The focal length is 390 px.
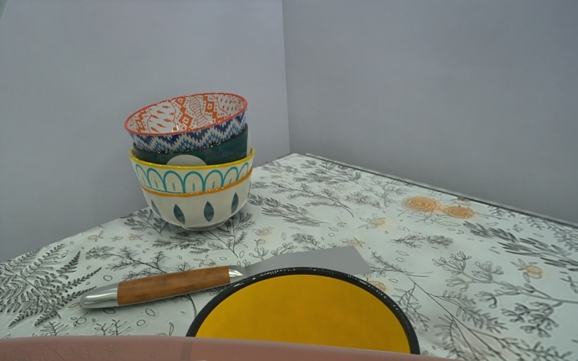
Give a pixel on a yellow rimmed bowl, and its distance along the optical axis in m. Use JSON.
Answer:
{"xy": [198, 181], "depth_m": 0.347}

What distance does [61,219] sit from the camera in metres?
0.447

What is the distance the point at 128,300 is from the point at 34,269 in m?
0.125

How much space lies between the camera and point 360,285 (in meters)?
0.175

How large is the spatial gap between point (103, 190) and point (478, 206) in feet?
1.426

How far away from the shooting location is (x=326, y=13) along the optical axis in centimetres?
54.7

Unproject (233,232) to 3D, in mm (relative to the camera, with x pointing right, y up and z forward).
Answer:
(-56, -53, 396)

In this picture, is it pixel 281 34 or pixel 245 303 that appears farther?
pixel 281 34

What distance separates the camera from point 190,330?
0.498 feet

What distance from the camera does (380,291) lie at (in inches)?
6.60

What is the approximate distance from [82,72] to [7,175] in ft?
0.431

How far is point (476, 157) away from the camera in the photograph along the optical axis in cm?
46.0

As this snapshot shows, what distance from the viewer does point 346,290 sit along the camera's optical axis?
0.181 metres

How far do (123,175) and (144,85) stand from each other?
11.4 centimetres

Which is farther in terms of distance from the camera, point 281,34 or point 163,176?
point 281,34

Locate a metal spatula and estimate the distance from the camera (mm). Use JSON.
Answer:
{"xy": [135, 294], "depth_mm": 293}

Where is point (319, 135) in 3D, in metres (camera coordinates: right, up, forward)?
(0.050, 0.072, 0.627)

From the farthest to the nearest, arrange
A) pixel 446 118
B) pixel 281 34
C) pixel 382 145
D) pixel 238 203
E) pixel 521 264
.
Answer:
pixel 281 34, pixel 382 145, pixel 446 118, pixel 238 203, pixel 521 264

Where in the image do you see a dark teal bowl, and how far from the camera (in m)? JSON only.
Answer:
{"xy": [218, 152], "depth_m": 0.347}

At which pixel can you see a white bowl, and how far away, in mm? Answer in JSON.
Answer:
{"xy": [226, 200], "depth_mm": 369}

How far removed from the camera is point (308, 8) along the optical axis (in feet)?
1.858
